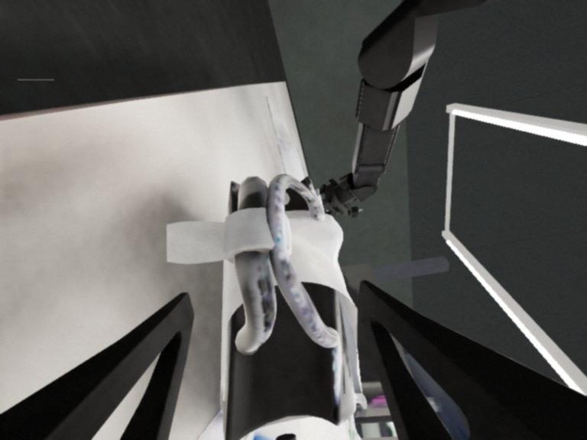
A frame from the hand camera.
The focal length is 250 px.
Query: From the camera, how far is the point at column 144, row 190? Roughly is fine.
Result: The depth is 0.19 meters.
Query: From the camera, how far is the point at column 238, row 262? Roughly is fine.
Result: The depth is 0.10 meters.
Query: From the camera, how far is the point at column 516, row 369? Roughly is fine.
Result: The depth is 0.05 meters.
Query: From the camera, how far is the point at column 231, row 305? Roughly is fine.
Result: The depth is 0.16 meters.
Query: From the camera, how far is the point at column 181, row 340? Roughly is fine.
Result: The depth is 0.09 meters.
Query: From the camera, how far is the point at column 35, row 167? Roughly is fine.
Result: The depth is 0.12 meters.
